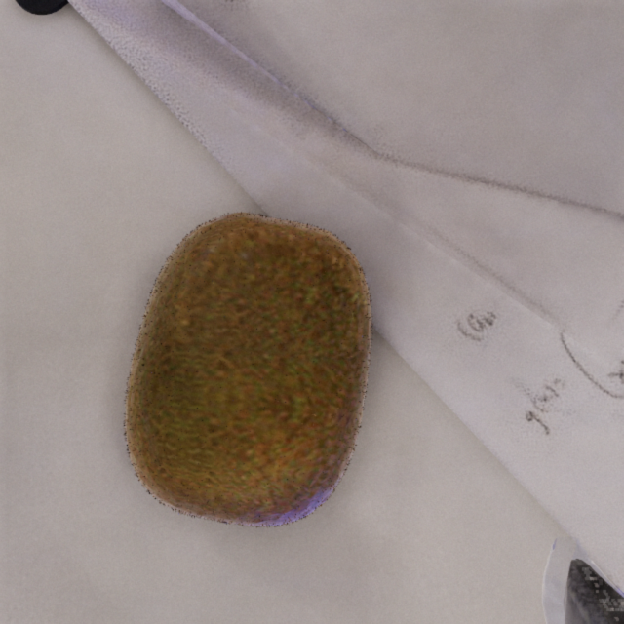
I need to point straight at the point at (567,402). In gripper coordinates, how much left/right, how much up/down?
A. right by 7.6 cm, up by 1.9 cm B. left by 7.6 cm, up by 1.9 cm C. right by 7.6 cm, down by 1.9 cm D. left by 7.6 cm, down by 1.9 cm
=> C.
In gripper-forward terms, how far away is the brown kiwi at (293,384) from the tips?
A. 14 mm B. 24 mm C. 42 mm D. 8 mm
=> C.
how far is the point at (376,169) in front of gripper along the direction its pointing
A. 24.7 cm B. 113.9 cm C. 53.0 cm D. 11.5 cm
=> D.
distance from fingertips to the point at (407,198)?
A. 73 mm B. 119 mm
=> B.
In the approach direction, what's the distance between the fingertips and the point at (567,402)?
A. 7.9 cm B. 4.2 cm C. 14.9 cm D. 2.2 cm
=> A.
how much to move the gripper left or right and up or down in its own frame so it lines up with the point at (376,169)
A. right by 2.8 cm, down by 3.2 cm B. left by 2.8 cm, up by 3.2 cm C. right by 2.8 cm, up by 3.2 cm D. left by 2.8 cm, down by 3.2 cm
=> C.
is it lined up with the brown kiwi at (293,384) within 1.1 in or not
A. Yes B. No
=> A.
